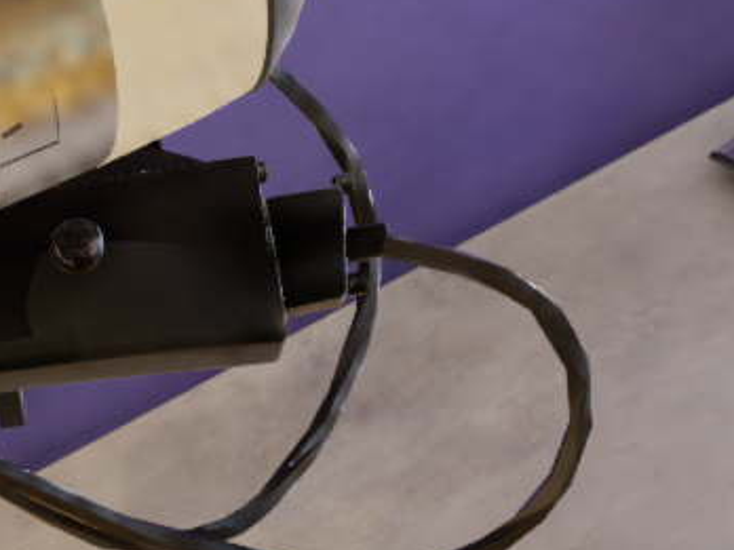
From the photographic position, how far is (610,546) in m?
0.729

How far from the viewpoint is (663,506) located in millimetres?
737

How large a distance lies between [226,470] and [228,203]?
1.192 ft

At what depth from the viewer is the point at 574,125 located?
896mm

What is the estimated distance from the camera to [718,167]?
0.857m

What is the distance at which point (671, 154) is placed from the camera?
2.848 feet

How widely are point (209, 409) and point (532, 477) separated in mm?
123

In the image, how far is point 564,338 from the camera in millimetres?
450

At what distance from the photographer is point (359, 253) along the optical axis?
1.454 feet

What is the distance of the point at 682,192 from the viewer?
850 mm

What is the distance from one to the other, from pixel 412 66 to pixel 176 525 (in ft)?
0.625

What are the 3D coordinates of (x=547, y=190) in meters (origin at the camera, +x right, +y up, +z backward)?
(0.070, 0.033, -0.906)

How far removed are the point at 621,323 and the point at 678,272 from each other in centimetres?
3.1

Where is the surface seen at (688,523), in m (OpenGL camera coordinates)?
(0.100, -0.077, -0.730)

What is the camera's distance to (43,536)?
78.0 cm

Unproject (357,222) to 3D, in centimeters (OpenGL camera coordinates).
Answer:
(-0.2, 1.1, -49.3)
